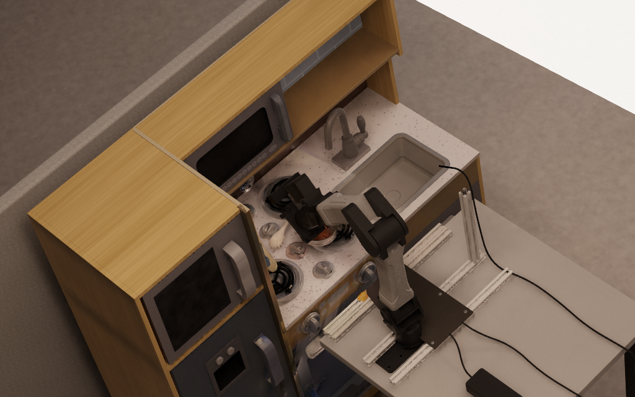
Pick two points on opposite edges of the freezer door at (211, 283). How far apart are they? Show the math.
Physical span ≈ 28.6 cm
Edges: (155, 331), (251, 249)
Span in the image = √((251 − 155)² + (331 − 249)²) = 126 px
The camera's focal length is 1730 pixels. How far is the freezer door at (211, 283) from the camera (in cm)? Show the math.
Depth = focal length × physical span / span in the image = 1730 × 28.6 / 126 = 392.7 cm
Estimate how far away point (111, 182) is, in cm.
384.0
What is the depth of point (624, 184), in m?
4.951
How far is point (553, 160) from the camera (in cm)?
504.9
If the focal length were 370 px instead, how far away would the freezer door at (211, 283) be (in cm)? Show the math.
Depth = focal length × physical span / span in the image = 370 × 28.6 / 126 = 84.0 cm
